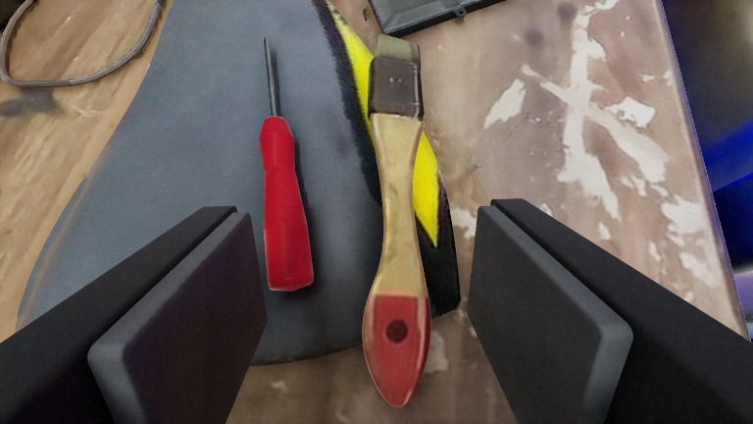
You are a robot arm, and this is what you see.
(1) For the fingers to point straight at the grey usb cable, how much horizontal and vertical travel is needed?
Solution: left 22 cm; up 6 cm
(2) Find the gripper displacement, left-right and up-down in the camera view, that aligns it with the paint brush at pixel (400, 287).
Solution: right 1 cm; down 3 cm
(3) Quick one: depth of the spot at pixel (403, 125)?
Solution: about 14 cm
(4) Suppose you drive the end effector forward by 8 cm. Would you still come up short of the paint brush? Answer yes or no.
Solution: no
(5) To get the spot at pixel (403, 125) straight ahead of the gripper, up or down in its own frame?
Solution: up
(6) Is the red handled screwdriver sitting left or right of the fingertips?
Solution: left
